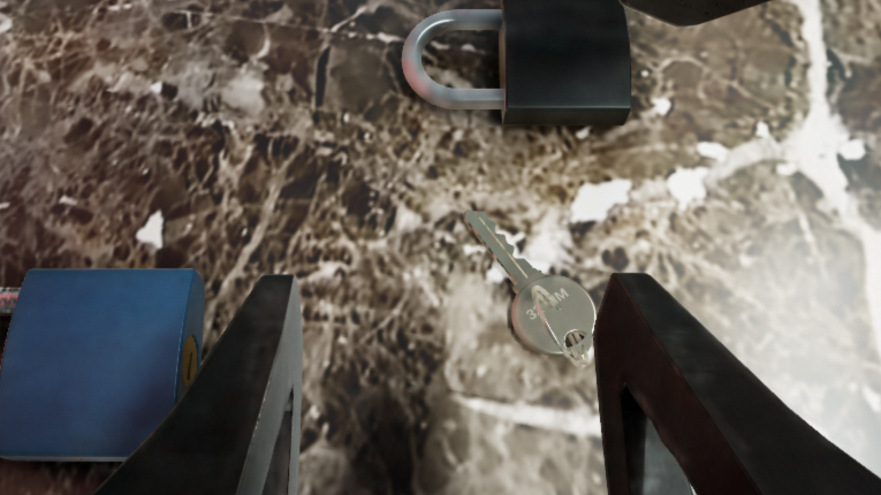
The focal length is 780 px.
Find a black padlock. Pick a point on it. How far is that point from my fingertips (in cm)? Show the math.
Where the fingertips would meet: pixel (451, 318), depth ≈ 10.5 cm
Black padlock: pixel (548, 38), depth ≈ 17.5 cm
Ahead = object depth - fingertip depth = 17.5 - 10.5 = 7.0 cm
Right of the fingertips ≈ 2.7 cm
Down from the fingertips ≈ -5.8 cm
Distance = √(ahead² + right² + down²) = √(7.0² + 2.7² + (-5.8)²) = 9.5 cm
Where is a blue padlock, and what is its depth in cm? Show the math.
Location: (93, 366)
Edges: (42, 269), (42, 461)
Span in pixels = 461 - 269 = 192 px
Actual span ≈ 3.8 cm
Depth = focal length × actual span / span in pixels = 780 × 3.8 / 192 = 15.4 cm
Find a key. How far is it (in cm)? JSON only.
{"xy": [538, 307], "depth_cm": 14.8}
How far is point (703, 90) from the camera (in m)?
0.185
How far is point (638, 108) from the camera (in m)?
0.184
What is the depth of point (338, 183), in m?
0.178
